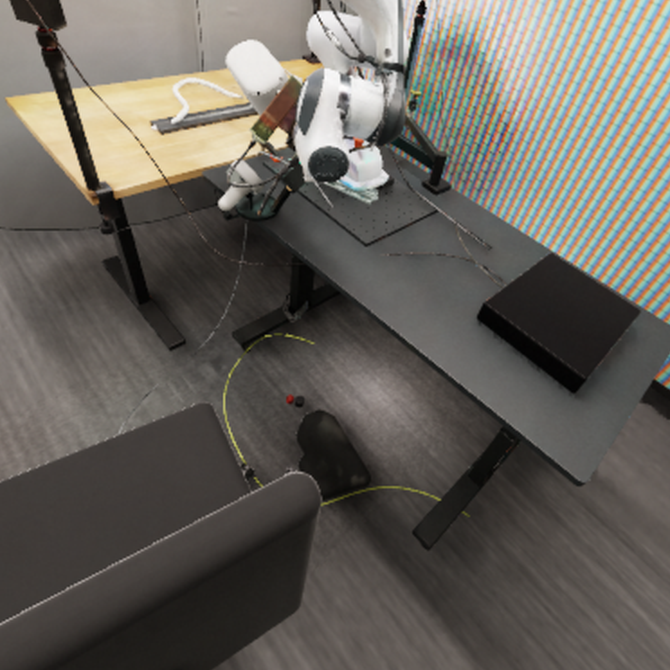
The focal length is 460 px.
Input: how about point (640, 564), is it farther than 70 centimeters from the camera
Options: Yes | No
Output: Yes
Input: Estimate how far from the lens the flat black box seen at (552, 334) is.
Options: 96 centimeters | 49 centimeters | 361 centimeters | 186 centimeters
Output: 96 centimeters
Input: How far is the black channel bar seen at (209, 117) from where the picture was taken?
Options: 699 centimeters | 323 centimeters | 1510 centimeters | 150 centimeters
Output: 150 centimeters
